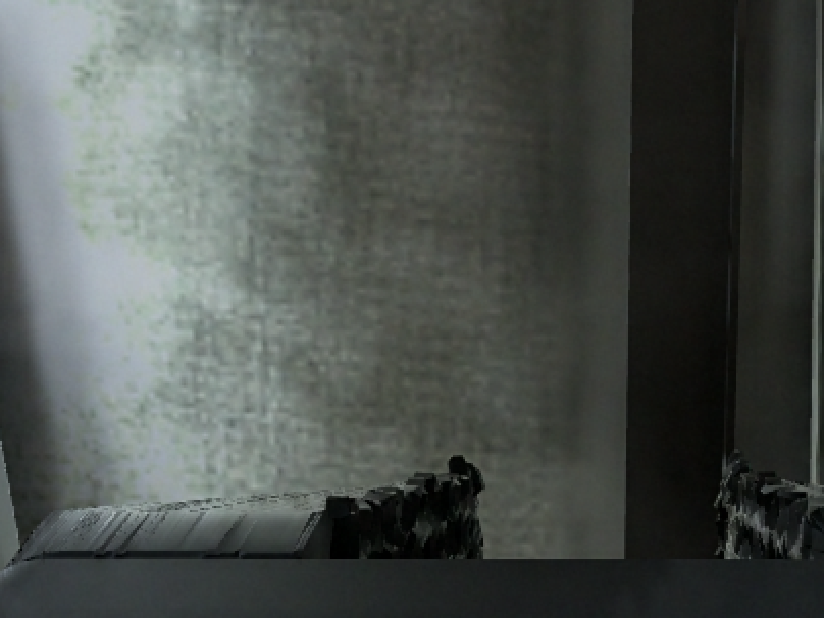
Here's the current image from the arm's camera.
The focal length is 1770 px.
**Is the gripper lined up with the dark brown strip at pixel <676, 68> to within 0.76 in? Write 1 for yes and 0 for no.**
0

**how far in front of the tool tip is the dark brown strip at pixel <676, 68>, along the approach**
2.9 cm

